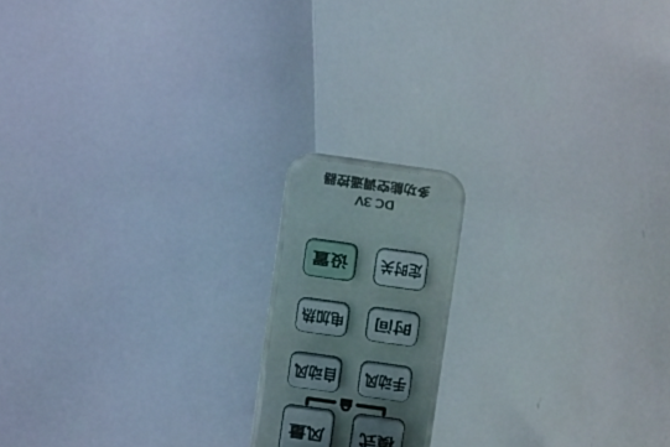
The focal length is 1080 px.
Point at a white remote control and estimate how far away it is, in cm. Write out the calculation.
Pixel: (323, 427)
Endpoints: (261, 360), (439, 384)
Size in the image = √((439 − 261)² + (384 − 360)²) = 180 px
True size ≈ 3.5 cm
Distance = focal length × true size / size in the image = 1080 × 3.5 / 180 = 21.0 cm
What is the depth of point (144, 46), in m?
0.651
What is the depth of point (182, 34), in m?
0.655
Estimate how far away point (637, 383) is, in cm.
35.1
